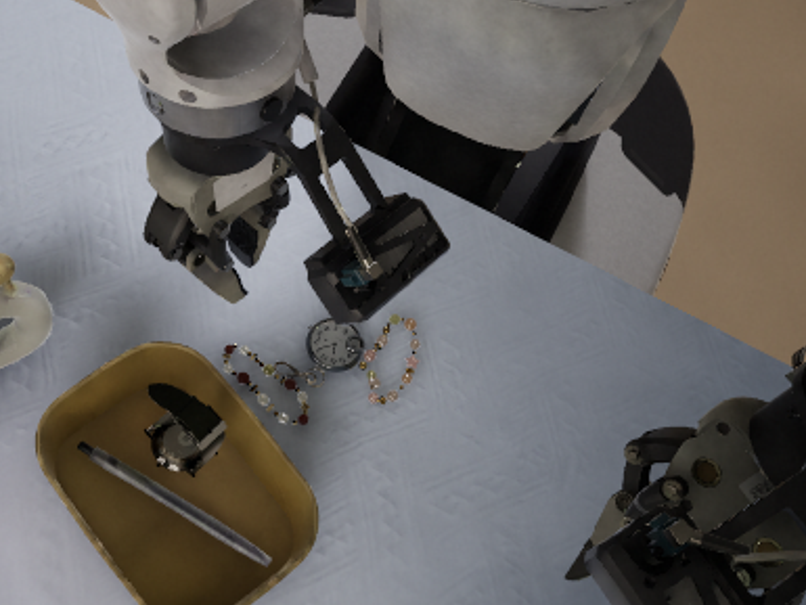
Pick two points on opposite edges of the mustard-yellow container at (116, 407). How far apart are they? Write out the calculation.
Physical size ≈ 17.2 cm
Opposite edges: (91, 372), (263, 596)
Size in pixels = √((263 - 91)² + (596 - 372)²) = 282 px
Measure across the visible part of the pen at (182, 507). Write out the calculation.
Physical size ≈ 14.2 cm
Opposite edges: (79, 443), (269, 561)
Size in pixels = √((269 - 79)² + (561 - 443)²) = 224 px
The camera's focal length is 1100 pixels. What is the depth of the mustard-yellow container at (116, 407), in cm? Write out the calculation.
Depth = focal length · physical size / size in pixels = 1100 · 17.2 / 282 = 67.1 cm
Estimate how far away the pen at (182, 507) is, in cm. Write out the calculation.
Depth = focal length · physical size / size in pixels = 1100 · 14.2 / 224 = 69.7 cm
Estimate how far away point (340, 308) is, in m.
0.53
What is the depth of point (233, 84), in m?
0.48
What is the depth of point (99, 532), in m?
0.69
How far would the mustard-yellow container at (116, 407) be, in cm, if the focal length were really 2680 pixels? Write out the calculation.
Depth = focal length · physical size / size in pixels = 2680 · 17.2 / 282 = 163.5 cm
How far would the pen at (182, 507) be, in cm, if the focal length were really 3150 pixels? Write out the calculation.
Depth = focal length · physical size / size in pixels = 3150 · 14.2 / 224 = 199.7 cm
